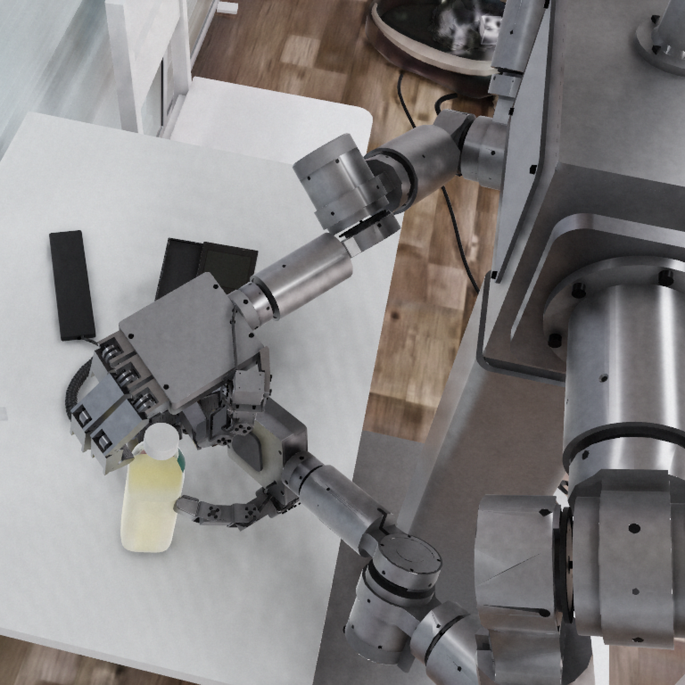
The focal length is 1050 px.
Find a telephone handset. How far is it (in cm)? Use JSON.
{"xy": [70, 296], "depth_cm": 141.3}
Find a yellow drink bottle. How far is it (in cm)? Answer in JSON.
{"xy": [141, 532], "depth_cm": 115.4}
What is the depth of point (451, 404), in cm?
117.3
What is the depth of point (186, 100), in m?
2.181
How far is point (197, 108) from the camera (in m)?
2.168
